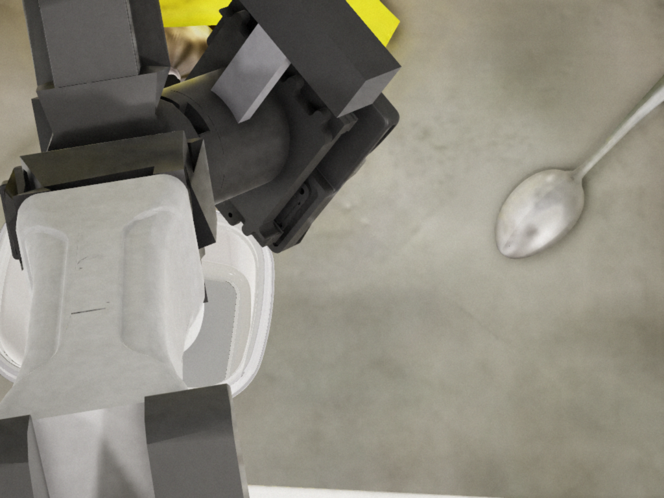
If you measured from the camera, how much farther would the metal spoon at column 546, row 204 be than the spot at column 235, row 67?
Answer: 0.28 m
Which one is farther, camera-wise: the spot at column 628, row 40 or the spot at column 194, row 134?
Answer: the spot at column 628, row 40
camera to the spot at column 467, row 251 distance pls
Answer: 1.21 m
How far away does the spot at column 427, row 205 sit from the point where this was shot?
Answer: 1.22 m
